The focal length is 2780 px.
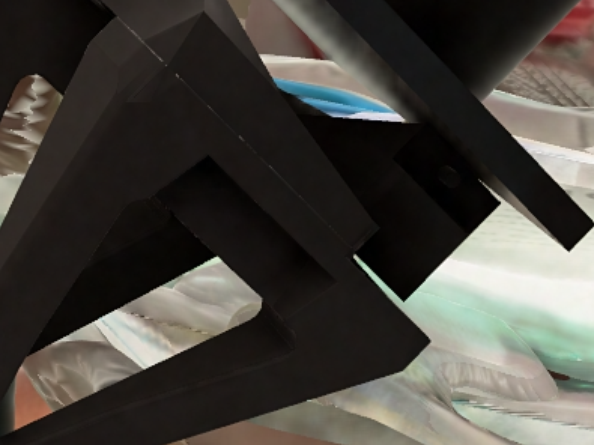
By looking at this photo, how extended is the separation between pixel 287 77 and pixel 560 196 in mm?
366

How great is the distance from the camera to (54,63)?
448 millimetres

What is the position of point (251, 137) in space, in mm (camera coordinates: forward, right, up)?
(398, -6, 12)

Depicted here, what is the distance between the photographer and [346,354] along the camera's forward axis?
16.43 inches

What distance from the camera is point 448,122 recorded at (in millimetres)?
395

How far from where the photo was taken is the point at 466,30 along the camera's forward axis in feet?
1.37

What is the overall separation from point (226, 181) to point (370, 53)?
0.096ft

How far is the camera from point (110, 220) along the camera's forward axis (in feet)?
1.32

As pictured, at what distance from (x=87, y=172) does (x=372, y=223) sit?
1.70 inches

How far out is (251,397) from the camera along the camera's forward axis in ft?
1.38

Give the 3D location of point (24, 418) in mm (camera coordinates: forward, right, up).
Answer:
(576, -56, -41)

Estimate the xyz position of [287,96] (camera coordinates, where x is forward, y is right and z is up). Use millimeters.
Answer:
(472, -2, 21)

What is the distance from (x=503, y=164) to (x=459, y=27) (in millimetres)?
27

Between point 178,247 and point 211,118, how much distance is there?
0.07 m

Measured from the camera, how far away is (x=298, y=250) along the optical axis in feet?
1.36

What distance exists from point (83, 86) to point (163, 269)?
70 millimetres

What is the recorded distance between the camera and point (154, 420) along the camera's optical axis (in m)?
0.42

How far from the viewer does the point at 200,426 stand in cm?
42.4
